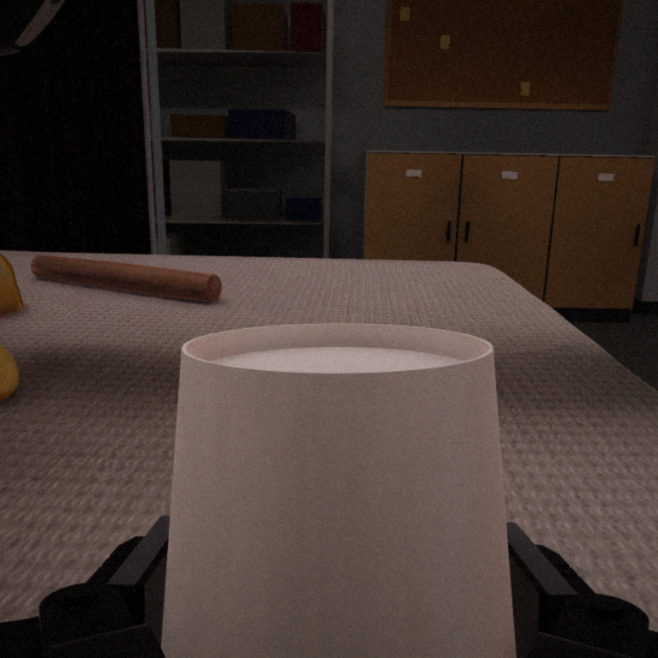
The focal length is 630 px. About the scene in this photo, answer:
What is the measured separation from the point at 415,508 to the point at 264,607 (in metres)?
0.03

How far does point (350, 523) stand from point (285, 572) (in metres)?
0.01

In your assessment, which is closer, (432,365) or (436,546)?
(436,546)

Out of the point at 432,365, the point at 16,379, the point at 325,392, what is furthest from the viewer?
the point at 16,379

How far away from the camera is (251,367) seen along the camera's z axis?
0.367 ft

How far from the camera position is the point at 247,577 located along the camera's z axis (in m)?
0.09

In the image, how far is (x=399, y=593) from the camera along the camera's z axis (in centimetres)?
8.5

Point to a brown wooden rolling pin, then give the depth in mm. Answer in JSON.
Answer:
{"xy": [155, 282], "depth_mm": 611}

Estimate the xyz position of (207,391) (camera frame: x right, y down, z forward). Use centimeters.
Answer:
(-1.7, 0.9, 9.0)

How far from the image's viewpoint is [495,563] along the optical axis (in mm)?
96

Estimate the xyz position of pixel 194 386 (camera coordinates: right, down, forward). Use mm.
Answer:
(-20, 9, 93)

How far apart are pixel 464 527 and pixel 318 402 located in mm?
29

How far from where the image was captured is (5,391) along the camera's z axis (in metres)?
0.35

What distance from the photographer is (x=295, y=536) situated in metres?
0.08

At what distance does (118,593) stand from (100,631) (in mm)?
11

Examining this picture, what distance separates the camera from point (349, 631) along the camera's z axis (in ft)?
0.28

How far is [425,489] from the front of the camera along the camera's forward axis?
0.09 m

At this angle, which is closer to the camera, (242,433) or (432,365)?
(242,433)
